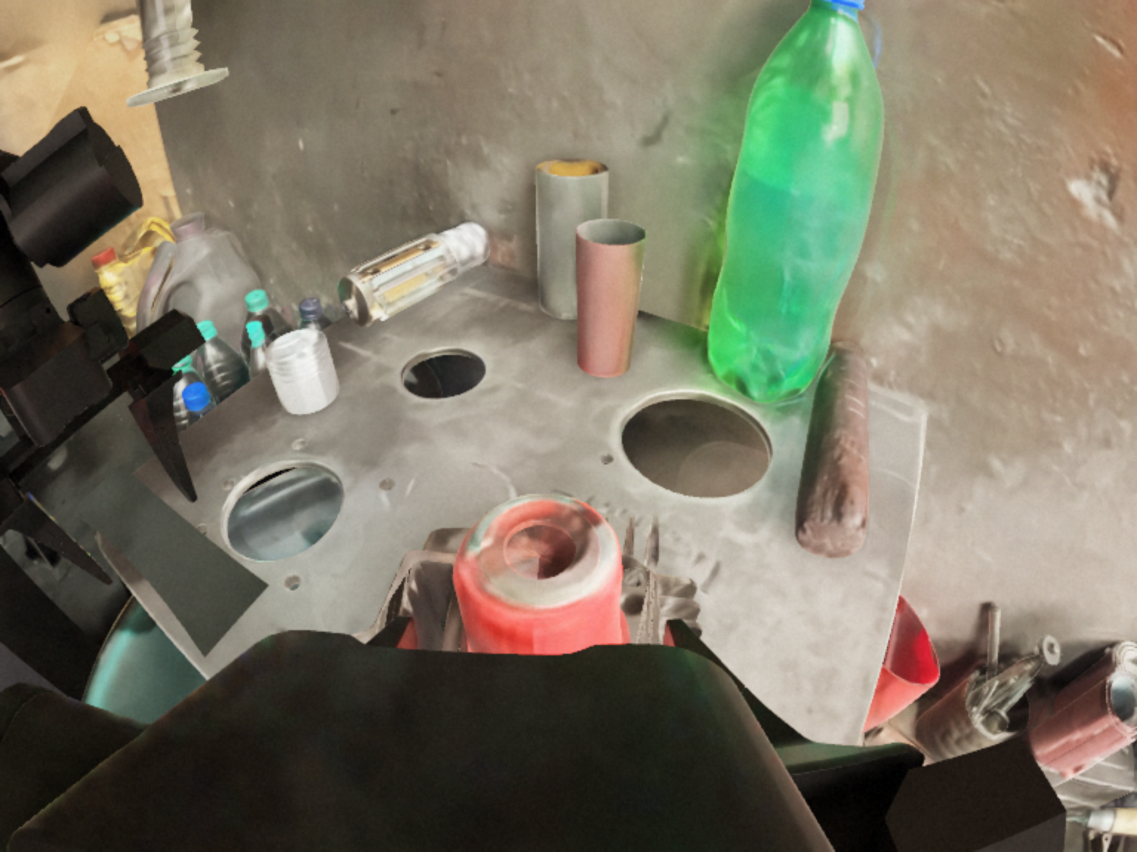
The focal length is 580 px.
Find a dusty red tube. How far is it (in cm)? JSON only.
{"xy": [612, 255], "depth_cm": 33.1}
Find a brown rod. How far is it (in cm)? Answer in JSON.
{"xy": [838, 401], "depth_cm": 32.8}
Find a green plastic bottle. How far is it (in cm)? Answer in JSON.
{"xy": [809, 102], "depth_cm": 24.5}
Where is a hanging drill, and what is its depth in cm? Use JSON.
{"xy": [172, 33], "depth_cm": 9.6}
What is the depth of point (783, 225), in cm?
29.0
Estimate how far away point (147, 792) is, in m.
0.019
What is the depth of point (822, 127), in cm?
24.9
